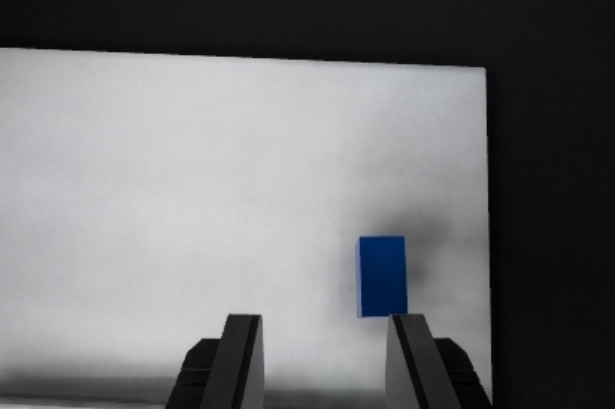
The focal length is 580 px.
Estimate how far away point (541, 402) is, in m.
0.17
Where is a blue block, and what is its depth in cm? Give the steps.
Position in the image: (379, 258)
Opposite edges: (381, 236), (381, 317)
Size in the image = 317 − 236 = 81 px
Physical size ≈ 2.1 cm
Depth = focal length × physical size ÷ size in the image = 580 × 2.1 ÷ 81 = 15.0 cm
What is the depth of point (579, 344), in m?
0.18
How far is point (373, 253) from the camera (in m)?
0.15
